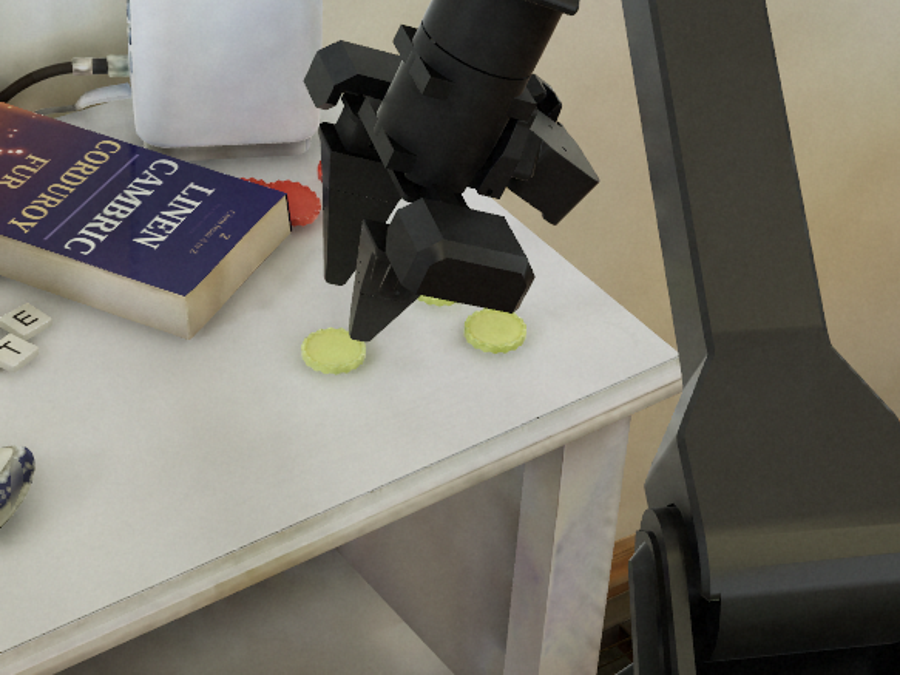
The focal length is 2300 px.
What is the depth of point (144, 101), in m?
1.247
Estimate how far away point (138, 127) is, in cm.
126.3
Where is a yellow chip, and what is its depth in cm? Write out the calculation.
Location: (348, 352)
Edge pixels: (301, 351), (365, 351)
Apparent size = 365 − 301 = 64 px
Real size ≈ 3.2 cm
Depth = focal length × real size / apparent size = 2300 × 3.2 / 64 = 115.0 cm
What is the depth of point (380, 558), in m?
1.401
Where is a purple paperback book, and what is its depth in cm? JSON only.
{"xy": [93, 230], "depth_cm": 116.6}
